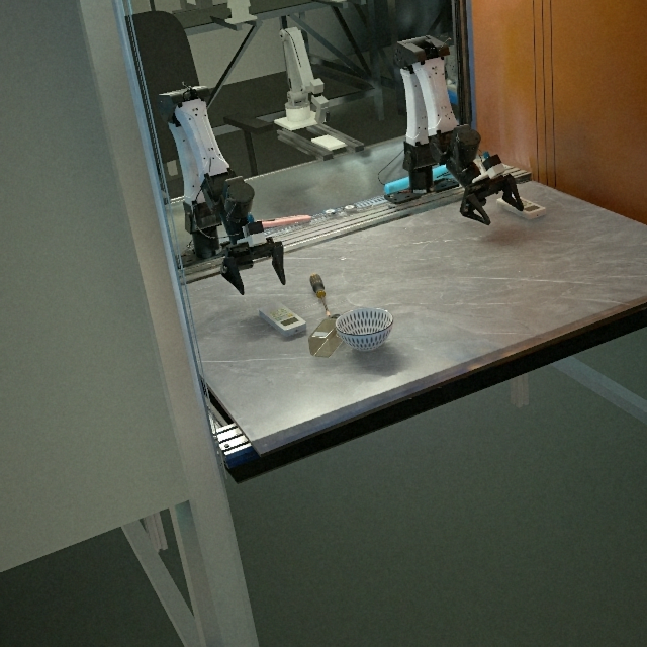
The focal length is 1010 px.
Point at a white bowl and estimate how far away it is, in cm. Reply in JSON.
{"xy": [363, 329], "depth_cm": 200.7}
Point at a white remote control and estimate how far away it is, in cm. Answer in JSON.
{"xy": [287, 327], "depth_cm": 206.0}
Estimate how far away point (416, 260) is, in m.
2.325
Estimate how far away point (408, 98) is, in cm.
253.7
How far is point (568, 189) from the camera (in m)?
2.626
